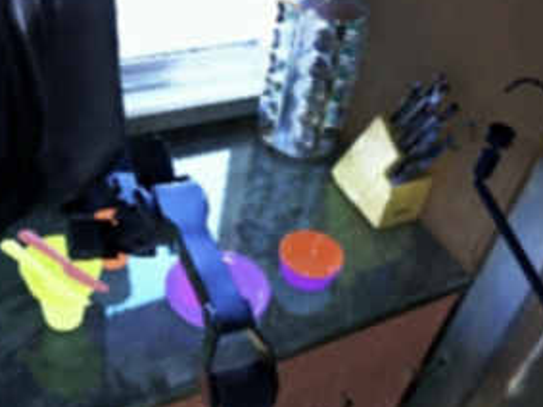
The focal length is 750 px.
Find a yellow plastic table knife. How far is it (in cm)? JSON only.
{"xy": [64, 288], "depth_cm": 110.2}
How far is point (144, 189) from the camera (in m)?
0.948
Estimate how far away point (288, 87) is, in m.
1.541
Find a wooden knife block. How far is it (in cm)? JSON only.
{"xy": [403, 144], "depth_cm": 140.9}
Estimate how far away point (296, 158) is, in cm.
162.4
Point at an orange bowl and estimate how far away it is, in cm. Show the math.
Pixel: (294, 252)
Edges: (280, 254), (342, 254)
Span in the image = 342 - 280 = 62 px
Physical span ~ 11.7 cm
Depth = focal length * physical span / span in the image = 750 * 11.7 / 62 = 141.5 cm
